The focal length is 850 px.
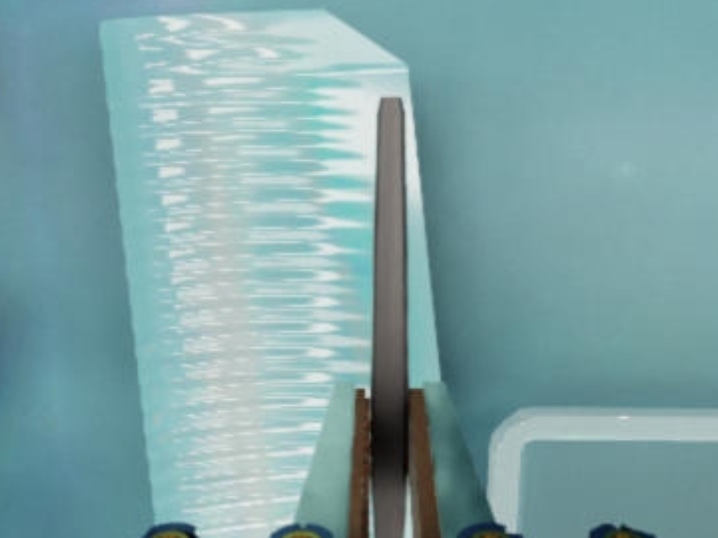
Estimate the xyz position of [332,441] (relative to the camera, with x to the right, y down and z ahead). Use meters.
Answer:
(-0.005, 0.031, 0.157)

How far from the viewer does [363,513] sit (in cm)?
14.0

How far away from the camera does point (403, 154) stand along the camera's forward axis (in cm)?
16.1

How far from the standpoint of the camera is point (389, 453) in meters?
0.18

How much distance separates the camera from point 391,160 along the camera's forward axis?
0.529 ft

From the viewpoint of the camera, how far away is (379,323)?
0.560 feet

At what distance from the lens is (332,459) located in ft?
0.49

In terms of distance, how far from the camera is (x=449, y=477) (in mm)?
145

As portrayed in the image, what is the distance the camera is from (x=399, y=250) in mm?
166

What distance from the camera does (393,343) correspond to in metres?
0.17
